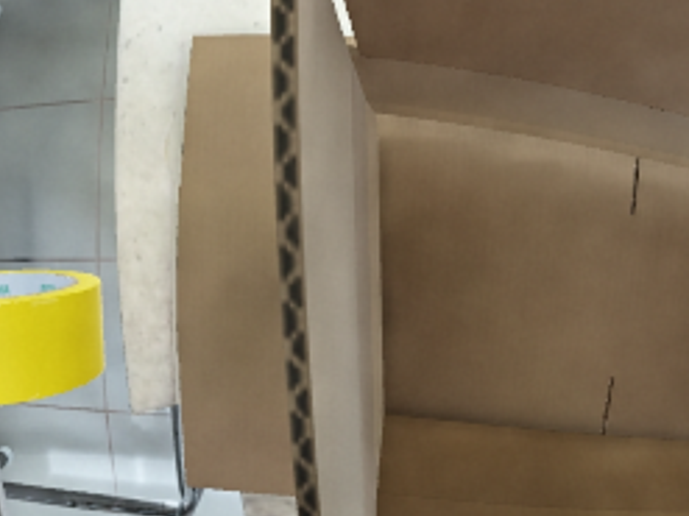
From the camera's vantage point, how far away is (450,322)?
1.417 feet

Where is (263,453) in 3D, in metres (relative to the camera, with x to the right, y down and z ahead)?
(-0.065, 0.151, 0.450)

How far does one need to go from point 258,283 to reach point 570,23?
34.4cm

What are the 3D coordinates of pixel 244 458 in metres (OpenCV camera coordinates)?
(-0.081, 0.157, 0.451)

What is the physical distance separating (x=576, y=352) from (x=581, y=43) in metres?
0.348

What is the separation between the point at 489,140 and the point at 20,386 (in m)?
0.336

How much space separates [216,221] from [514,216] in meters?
0.216

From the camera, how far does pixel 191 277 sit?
17.24 inches

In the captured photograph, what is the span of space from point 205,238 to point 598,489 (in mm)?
326

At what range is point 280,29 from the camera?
0.063 m

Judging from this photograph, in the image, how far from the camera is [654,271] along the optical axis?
0.420 meters

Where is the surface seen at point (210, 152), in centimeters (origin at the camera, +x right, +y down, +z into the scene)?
(-9.7, -7.8, 42.7)

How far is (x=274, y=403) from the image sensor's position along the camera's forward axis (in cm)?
44.5

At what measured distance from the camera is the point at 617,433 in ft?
1.426

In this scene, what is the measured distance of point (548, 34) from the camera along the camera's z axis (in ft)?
0.416

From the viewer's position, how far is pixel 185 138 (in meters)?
0.427

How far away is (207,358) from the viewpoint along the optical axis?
444 mm
